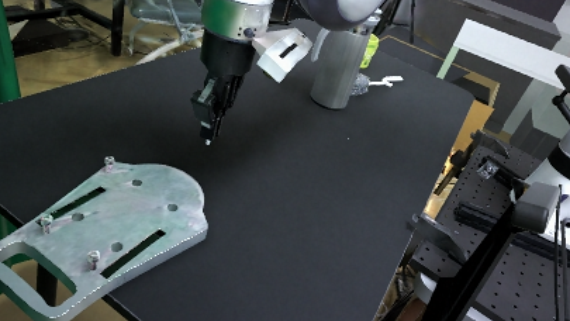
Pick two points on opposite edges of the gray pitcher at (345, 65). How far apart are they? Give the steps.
Real span ~ 8.7 cm
Opposite edges: (324, 58), (358, 70)
Span in the image = sqrt((358 - 324)**2 + (70 - 58)**2) = 36 px
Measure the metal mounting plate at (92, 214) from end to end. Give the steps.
Real span ~ 27.8 cm
Opposite edges: (5, 294), (193, 178)
Span in the image = sqrt((193 - 5)**2 + (294 - 178)**2) = 221 px
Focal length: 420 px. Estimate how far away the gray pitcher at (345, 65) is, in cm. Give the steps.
Distance from the camera = focal length * real span / span in the image = 420 * 8.7 / 36 = 101.5 cm
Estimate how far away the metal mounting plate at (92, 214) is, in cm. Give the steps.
Distance from the camera = focal length * real span / span in the image = 420 * 27.8 / 221 = 52.8 cm
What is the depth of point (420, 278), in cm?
67.6
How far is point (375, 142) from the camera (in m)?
0.96
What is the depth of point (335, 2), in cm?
46.2
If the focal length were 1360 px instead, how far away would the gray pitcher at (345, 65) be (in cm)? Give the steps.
Distance from the camera = focal length * real span / span in the image = 1360 * 8.7 / 36 = 328.7 cm
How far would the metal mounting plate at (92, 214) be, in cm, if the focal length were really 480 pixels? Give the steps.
Distance from the camera = focal length * real span / span in the image = 480 * 27.8 / 221 = 60.4 cm
